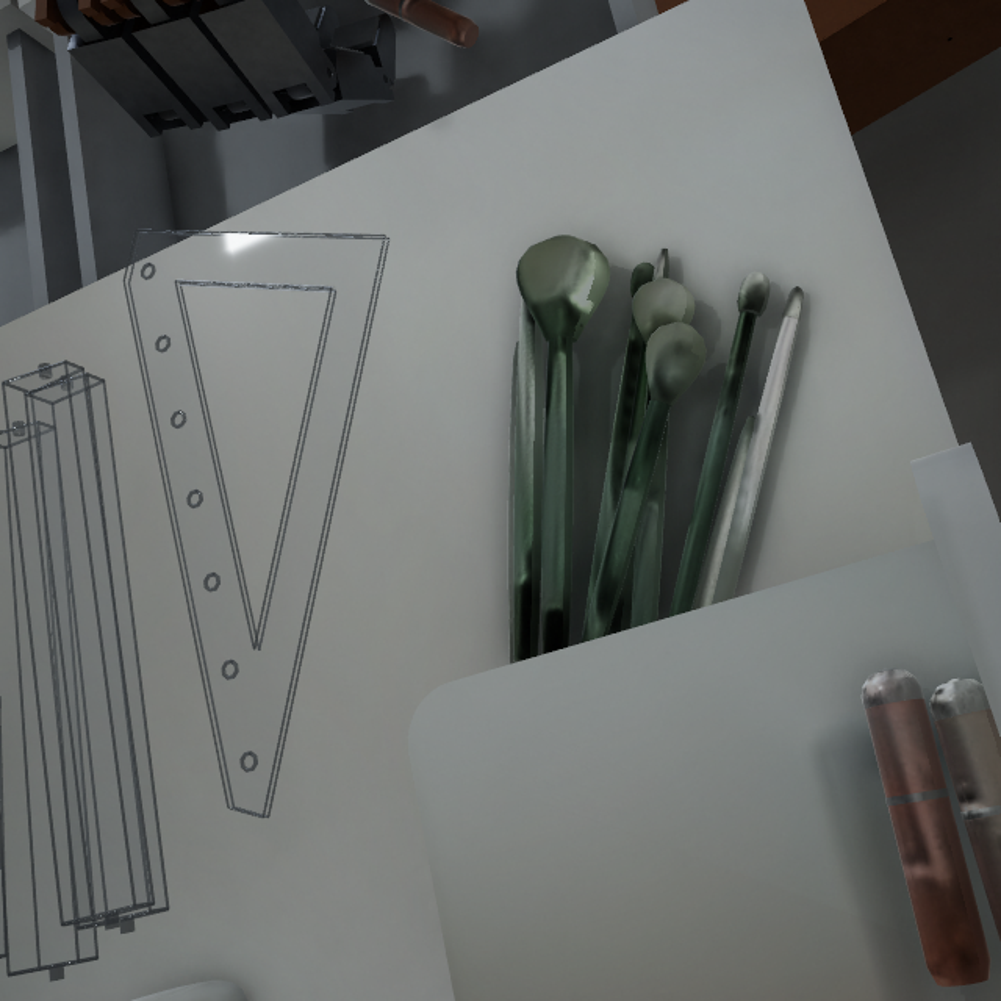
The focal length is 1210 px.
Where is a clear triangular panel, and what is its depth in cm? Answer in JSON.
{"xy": [246, 743], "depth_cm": 50.9}
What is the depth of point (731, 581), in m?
0.435
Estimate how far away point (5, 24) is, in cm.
70.5
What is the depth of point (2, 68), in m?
0.738
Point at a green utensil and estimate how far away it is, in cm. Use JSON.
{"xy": [563, 299], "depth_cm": 46.8}
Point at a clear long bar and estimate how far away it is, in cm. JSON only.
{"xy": [105, 782], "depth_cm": 52.2}
